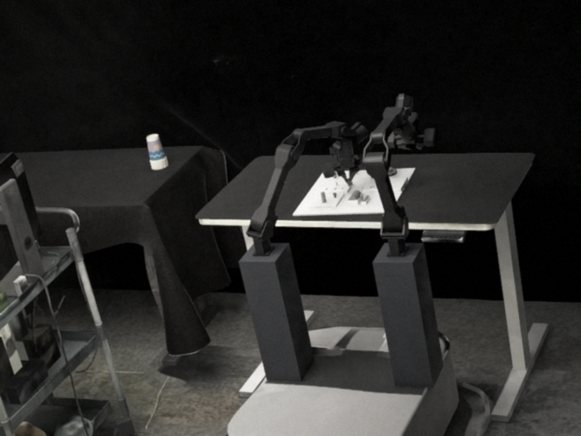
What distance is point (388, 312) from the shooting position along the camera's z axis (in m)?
3.99

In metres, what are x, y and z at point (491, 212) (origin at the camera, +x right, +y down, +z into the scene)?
(0.701, -0.020, 4.086)

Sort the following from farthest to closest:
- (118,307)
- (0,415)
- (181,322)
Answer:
(118,307) > (181,322) > (0,415)

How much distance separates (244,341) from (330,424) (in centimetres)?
128.3

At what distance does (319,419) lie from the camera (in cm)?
402.7

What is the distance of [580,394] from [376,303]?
3.890 feet

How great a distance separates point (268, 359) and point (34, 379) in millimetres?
844

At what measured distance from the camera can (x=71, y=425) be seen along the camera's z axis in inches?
175.14

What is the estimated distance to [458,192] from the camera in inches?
168.74

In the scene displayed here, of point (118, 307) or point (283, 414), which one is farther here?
point (118, 307)

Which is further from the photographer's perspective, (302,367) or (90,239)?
(90,239)

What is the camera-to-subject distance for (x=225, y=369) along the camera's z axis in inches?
198.41

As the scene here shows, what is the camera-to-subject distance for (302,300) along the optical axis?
5458 millimetres

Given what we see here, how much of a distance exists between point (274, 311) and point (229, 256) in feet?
4.04

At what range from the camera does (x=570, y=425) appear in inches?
166.21

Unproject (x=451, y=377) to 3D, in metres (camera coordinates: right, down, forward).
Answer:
(0.592, 0.586, 4.312)

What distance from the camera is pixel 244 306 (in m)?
5.51
